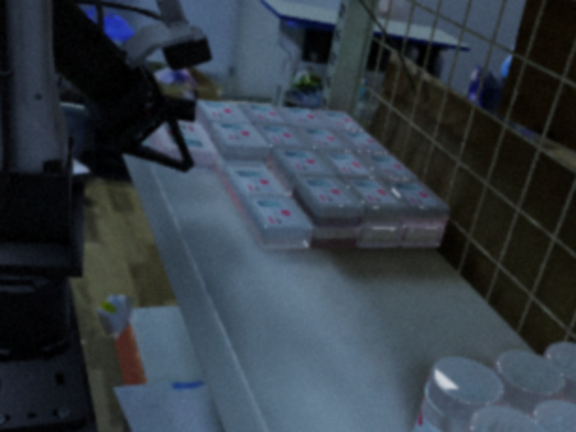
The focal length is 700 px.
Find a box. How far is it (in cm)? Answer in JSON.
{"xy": [286, 162], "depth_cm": 82.5}
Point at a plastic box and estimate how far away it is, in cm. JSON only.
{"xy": [192, 138], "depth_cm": 73.9}
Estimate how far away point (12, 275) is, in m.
0.473
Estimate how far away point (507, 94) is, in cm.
74.7
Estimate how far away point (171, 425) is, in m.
0.893
